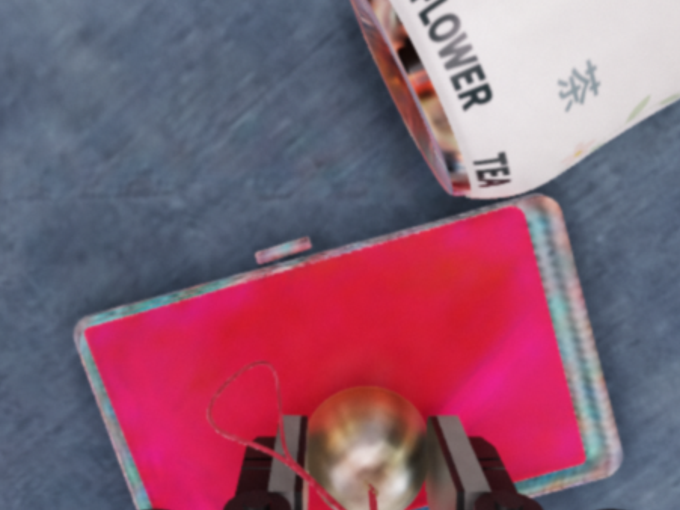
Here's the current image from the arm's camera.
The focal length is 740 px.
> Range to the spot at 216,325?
0.188 m
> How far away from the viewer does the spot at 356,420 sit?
0.168 m
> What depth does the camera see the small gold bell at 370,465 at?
0.164 m
